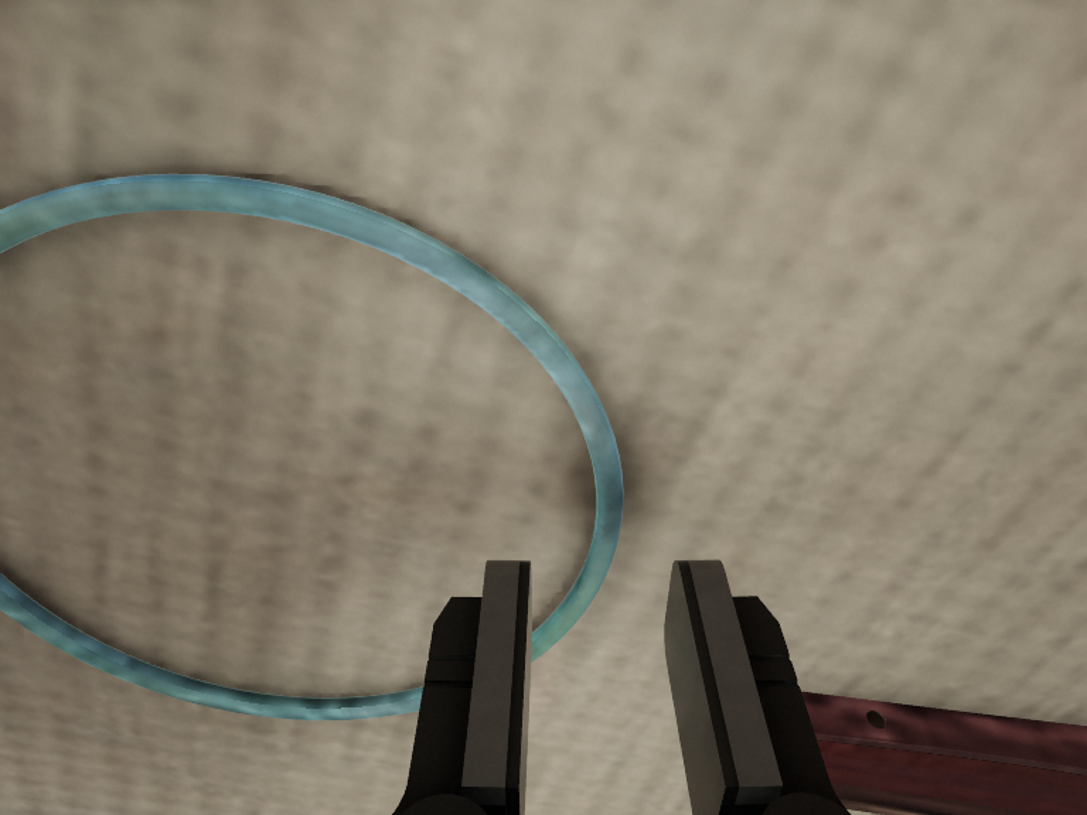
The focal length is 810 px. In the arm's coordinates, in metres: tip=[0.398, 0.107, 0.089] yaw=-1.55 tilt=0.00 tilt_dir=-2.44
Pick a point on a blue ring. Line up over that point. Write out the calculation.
Blue ring: at (174, 188)
Going straight down, the gripper lands at: (591, 485)
Offset right in the picture: about -0.059 m
Offset up in the picture: about 0.058 m
Picture right, in the arm's axes = (cos(yaw), sin(yaw)) = (cos(-1.55), sin(-1.55)) = (0.021, -1.000)
Picture up, in the arm's axes = (-sin(yaw), cos(yaw)) = (1.000, 0.021)
Move = offset right * picture right + offset up * picture up = -0.059 * (0.021, -1.000) + 0.058 * (1.000, 0.021) = (0.057, 0.060) m
Goal = tip + move = (0.398, 0.107) + (0.057, 0.060) = (0.455, 0.167) m
Distance to move = sqrt(0.057^2 + 0.060^2) = 0.083 m
Lined up before moving (within 0.02 m)? 0.083 >= 0.02, so no
